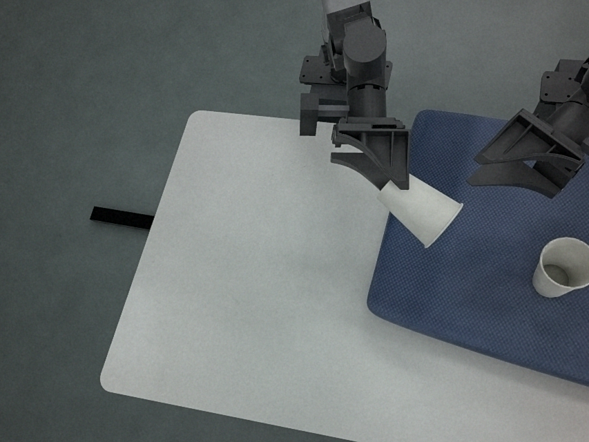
How far into the scene is the white cup near (433, 206), counting from the camera? (in cm) Return JSON. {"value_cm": 67}
In this picture, how far from the camera is the long black bar near (99, 217)? (in cm) Return JSON. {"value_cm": 190}
Looking at this photo, what's the depth of the surface at (55, 373)? (in cm) Return JSON. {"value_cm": 176}
Is the surface at (379, 127) or the surface at (110, 419) the nearer one? Return JSON. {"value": "surface at (379, 127)"}
The surface at (416, 290) and the surface at (67, 434): which one is nearer to the camera? Return JSON. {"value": "surface at (416, 290)"}
What depth would a depth sensor at the camera report for the surface at (554, 49)? (in cm) Return JSON. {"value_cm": 183}
What's the distance from my viewpoint to the surface at (132, 419)? (in cm) Return JSON. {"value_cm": 166}
